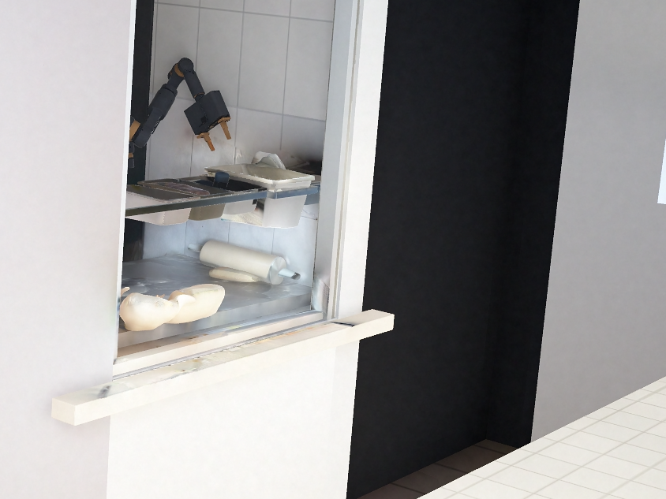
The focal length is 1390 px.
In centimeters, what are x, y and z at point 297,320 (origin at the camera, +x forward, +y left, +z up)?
(408.3, 10.3, -20.8)

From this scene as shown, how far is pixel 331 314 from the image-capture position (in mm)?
4196

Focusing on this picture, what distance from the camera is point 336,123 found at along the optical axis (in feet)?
13.383

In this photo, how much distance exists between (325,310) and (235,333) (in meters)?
0.412

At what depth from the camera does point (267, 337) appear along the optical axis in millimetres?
3945

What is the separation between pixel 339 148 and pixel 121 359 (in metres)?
0.984

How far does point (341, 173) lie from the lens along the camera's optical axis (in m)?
4.103

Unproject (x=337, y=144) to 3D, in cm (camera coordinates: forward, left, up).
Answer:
(408.6, -1.3, 30.8)

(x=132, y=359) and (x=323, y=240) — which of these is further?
(x=323, y=240)

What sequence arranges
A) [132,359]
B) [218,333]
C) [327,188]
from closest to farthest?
[132,359] < [218,333] < [327,188]

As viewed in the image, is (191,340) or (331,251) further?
(331,251)

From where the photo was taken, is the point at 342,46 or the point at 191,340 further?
the point at 342,46

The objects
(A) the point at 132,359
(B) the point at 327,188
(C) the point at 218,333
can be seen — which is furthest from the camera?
(B) the point at 327,188

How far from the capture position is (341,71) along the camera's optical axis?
4.048 m

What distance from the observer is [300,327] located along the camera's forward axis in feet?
13.359

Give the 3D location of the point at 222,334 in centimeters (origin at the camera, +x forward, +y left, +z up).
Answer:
(382.5, 30.4, -23.4)

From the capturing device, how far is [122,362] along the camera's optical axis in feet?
11.439

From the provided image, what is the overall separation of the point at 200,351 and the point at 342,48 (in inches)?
38.90

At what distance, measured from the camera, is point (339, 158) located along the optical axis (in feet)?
13.407

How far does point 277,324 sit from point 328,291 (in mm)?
237

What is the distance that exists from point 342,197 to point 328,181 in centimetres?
6.3

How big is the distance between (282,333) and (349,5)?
96.5 centimetres

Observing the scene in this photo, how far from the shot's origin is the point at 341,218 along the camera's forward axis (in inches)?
163.45
